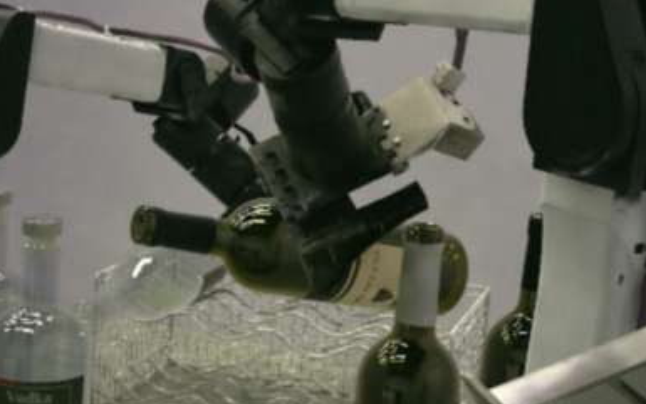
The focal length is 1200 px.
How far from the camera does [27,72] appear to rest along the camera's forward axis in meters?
0.98

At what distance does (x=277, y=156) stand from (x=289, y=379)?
534 mm

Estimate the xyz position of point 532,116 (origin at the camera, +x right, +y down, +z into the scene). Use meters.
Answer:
(0.105, -0.043, 0.604)

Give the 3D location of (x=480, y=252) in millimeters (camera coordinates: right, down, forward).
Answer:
(190, 60, 1441)

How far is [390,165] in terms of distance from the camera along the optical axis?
868 millimetres

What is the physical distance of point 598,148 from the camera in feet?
1.88

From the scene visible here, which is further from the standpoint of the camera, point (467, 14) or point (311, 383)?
point (311, 383)

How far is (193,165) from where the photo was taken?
123.7cm

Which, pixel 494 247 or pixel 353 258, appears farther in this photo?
pixel 494 247

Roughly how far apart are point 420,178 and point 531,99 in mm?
851

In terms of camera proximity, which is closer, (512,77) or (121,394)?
(121,394)

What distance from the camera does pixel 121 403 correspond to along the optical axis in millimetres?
1274

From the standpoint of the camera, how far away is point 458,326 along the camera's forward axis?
3.701 ft

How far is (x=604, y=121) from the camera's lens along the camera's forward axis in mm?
569

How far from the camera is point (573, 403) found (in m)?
0.33

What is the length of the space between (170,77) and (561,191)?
0.61 meters

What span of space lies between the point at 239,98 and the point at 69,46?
24.5 cm

